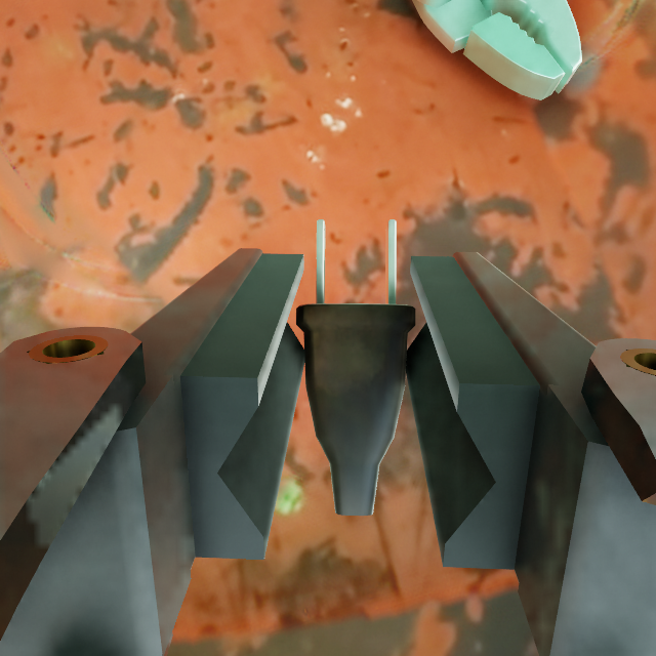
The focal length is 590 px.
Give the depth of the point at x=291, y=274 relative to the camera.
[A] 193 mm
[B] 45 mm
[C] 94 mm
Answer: [C]
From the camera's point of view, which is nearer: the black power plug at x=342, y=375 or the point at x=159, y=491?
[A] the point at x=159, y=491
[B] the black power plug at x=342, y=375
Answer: [A]
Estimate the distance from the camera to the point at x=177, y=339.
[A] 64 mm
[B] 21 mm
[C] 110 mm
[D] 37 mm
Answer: [A]
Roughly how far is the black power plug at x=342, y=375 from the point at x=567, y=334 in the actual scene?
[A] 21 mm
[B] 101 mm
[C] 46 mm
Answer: [C]
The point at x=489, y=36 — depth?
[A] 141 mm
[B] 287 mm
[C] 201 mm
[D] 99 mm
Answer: [A]
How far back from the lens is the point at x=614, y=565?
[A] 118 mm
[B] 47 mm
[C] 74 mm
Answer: [B]
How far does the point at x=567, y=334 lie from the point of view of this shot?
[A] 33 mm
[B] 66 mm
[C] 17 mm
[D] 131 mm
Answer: [B]
